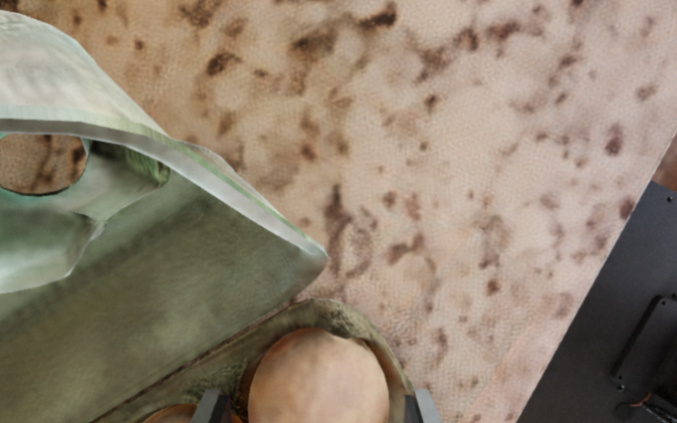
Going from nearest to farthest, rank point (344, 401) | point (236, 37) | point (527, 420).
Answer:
point (344, 401)
point (236, 37)
point (527, 420)

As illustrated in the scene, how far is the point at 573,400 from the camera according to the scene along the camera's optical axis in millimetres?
772

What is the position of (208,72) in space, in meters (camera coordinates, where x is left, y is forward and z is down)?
(0.048, 0.156, -0.050)

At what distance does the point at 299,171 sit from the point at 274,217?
0.087 metres

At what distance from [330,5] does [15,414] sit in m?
0.171

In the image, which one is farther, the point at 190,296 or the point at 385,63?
the point at 385,63

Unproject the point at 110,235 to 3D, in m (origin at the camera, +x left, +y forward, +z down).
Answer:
(0.065, 0.121, 0.007)

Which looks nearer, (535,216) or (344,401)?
(344,401)

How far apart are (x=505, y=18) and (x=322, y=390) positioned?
140 millimetres

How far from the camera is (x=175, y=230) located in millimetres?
129

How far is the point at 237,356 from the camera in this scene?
0.425 ft

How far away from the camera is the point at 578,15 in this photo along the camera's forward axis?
158 millimetres

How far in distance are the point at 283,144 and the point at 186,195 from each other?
4.7 cm

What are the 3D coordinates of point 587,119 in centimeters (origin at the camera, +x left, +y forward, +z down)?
(-9.1, 16.1, -3.4)

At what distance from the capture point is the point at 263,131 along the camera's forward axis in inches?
6.24

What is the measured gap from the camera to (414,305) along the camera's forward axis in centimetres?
16.5

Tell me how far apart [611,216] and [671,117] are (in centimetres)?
4.1

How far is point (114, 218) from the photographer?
0.115 m

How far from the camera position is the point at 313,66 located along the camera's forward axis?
0.157 meters

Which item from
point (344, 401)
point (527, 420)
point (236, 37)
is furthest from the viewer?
point (527, 420)

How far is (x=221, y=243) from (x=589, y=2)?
153 mm

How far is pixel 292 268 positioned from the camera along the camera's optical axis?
0.405ft
